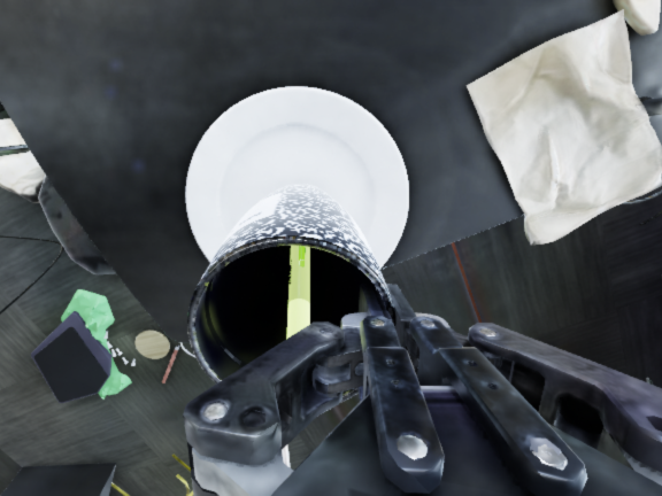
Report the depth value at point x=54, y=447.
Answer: 1373 millimetres
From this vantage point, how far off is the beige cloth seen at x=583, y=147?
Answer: 301 millimetres
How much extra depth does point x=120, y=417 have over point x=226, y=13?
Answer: 1078 millimetres
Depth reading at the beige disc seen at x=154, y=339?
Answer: 1172 millimetres
